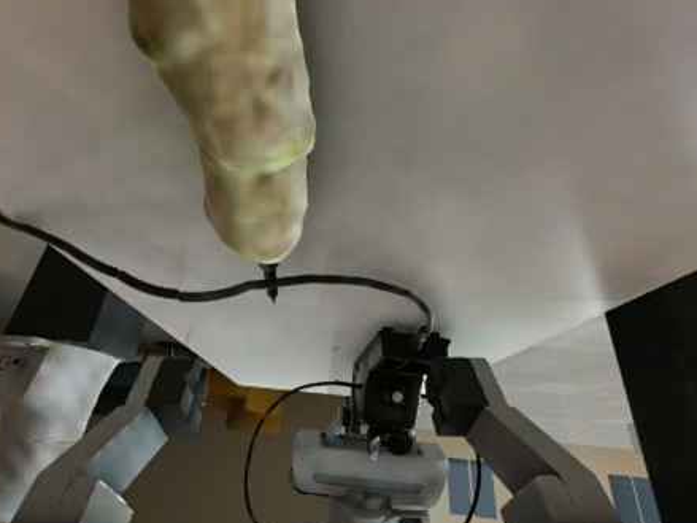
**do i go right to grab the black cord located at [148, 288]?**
No.

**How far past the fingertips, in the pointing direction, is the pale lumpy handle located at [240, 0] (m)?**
0.019m.

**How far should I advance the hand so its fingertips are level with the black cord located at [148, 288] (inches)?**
About 2.4in along the axis.

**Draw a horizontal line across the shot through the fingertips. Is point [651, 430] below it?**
Yes.

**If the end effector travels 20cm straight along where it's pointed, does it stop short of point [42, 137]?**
No.

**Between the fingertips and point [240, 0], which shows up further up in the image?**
In the image, point [240, 0] appears further up.

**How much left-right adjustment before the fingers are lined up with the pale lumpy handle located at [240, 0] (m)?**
0.014m to the left, more or less.

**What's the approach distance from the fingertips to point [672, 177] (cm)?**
6.4cm in the pointing direction.

